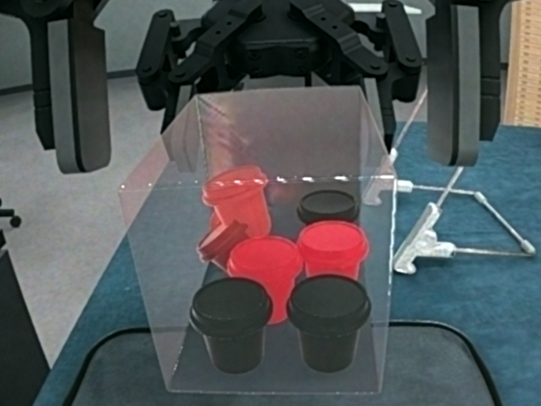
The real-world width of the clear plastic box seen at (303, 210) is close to seven centimetres.
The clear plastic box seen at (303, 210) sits thirteen centimetres from the camera.
